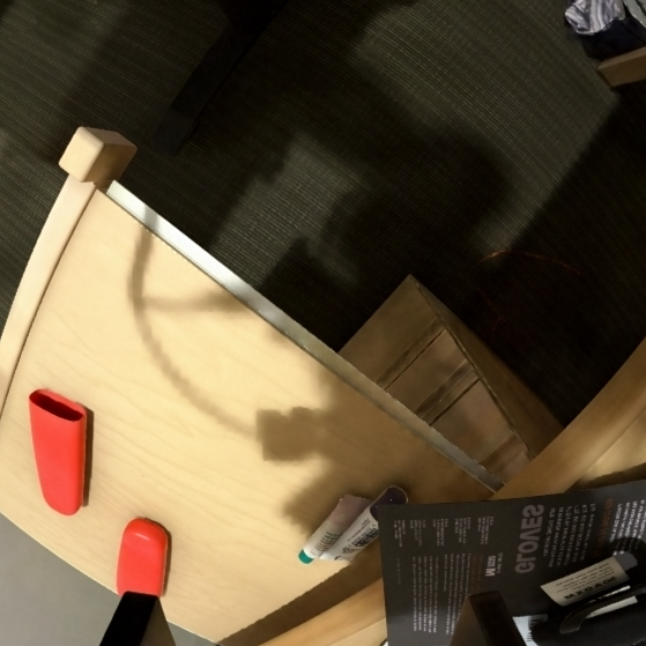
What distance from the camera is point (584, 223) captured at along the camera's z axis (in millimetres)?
835

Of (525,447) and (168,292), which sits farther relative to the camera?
(525,447)

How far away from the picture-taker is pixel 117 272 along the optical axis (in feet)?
0.647

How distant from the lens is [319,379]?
21.6 centimetres

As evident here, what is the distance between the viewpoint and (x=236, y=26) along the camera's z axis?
64.4 cm

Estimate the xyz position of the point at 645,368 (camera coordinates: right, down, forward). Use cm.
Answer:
(14.9, 2.0, 14.7)

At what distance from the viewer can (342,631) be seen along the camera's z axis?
199 mm

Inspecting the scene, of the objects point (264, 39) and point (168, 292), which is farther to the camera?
point (264, 39)

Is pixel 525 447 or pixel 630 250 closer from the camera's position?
pixel 525 447

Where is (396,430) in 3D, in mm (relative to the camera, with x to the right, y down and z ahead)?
(43, 62, 227)

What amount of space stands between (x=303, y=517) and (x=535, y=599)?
0.514ft

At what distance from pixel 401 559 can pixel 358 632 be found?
0.243 feet

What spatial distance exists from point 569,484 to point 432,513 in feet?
0.211

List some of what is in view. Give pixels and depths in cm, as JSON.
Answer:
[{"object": "drawer", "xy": [401, 331], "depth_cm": 65.6}, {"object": "red case", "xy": [67, 425], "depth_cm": 20.9}, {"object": "black glove", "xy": [595, 631], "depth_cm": 12.0}, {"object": "white tube", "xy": [334, 527], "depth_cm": 24.1}]

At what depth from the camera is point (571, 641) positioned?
4.98 inches

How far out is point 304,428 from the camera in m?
0.227

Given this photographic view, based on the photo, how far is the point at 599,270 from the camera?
872 millimetres

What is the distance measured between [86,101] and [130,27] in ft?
0.677
